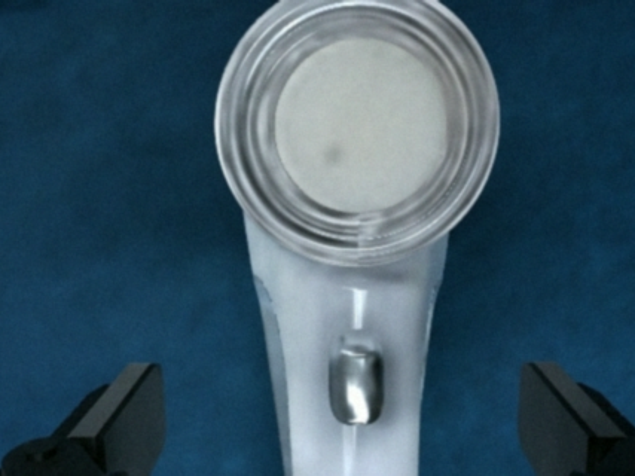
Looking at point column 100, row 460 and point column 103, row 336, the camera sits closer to point column 100, row 460.
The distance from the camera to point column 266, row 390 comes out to 0.228 meters.
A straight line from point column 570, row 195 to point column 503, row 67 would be 0.051 meters long.
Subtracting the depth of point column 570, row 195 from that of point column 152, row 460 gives -0.078 meters.
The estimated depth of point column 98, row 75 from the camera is 0.208 meters.
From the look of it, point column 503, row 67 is 0.206 meters from the camera.
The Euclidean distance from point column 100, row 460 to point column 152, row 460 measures 0.030 meters.
